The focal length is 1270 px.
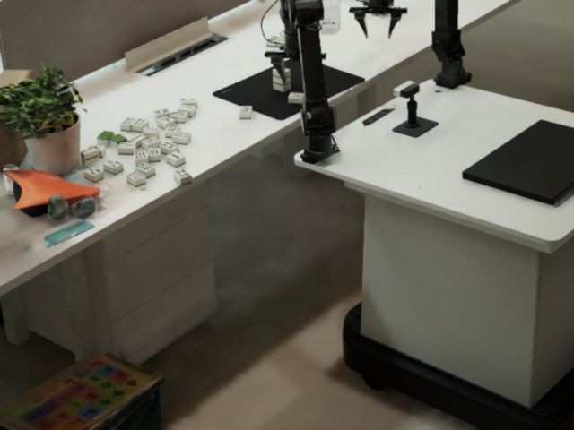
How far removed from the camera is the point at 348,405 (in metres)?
3.614

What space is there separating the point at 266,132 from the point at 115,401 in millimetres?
838

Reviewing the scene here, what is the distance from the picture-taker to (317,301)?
408.5 cm

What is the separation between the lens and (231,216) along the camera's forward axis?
4592 millimetres

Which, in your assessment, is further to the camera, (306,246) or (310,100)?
(306,246)

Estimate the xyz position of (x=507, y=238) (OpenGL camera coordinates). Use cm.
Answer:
(52.1, -5.6, -299.7)

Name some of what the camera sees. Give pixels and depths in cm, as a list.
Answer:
- potted plant (51, 128): 326.7 cm
- laptop (526, 154): 321.3 cm
- flat teal strip (62, 233): 303.2 cm

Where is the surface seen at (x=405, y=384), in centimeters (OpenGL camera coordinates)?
(33.4, -47.7, -355.4)

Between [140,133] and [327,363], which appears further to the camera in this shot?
[327,363]

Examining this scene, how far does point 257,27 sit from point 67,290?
1128 millimetres

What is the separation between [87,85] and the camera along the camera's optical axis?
3.803 m

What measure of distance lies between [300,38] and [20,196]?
2.648 feet

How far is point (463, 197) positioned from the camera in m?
3.078

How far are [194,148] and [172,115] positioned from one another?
183mm

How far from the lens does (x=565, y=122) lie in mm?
3423

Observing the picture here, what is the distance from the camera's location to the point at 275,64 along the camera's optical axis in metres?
3.546

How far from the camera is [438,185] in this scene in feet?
10.300

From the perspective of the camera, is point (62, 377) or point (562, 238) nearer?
point (562, 238)
